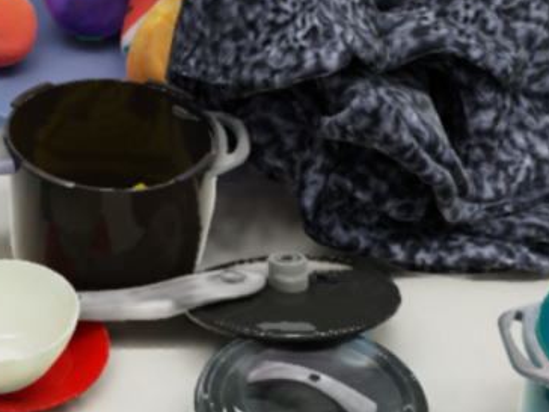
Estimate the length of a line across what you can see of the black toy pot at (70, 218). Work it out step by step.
Physical size: about 10.6 cm
Edges: (12, 244), (97, 78)
Size in pixels = sqrt((97 - 12)^2 + (244 - 78)^2) = 186 px
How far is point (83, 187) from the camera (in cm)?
83.9
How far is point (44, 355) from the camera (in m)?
0.80
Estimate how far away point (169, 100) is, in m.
0.92
